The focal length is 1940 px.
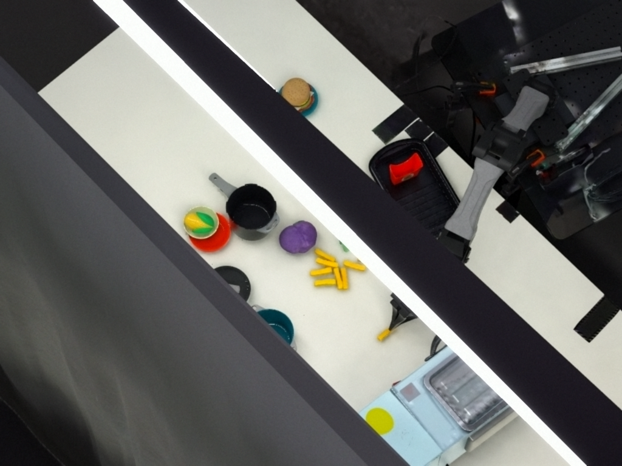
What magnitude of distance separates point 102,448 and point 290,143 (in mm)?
1702

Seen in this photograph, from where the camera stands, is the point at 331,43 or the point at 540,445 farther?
the point at 331,43

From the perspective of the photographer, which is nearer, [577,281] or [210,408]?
[210,408]

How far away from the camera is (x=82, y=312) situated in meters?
3.202

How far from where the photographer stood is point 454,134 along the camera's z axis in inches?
215.48

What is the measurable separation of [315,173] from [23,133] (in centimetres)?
42.3

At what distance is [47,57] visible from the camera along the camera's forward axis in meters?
5.534

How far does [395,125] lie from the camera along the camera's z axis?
4.621m

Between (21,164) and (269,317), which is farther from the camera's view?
(269,317)

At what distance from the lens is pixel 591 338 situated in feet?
14.553

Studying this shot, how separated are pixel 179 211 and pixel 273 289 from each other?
29.3 cm

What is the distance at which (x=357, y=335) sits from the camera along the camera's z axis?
4426 mm

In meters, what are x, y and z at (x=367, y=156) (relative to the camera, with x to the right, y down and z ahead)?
(0.133, -0.180, 4.589)

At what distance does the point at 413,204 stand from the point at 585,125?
17.83 inches

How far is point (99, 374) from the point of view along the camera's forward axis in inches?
139.40

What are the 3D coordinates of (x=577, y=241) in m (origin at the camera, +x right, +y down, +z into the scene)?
(0.738, 0.024, 5.362)

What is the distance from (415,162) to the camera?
454.4 centimetres

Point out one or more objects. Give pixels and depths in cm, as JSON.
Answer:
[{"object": "toy food", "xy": [197, 225], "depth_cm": 445.8}, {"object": "black saucepan", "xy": [248, 222], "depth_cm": 451.8}, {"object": "purple plush vegetable", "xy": [304, 239], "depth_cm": 445.0}, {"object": "toy hamburger", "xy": [297, 93], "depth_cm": 456.7}]
